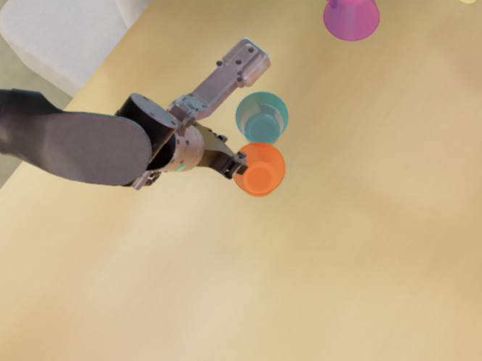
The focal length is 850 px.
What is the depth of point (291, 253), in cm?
123.0
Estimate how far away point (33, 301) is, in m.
1.182
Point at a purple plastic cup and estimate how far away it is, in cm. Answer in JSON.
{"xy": [341, 14], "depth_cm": 117.7}
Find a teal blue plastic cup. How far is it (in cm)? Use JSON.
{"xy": [265, 107], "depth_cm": 125.0}
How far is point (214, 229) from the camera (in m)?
1.232
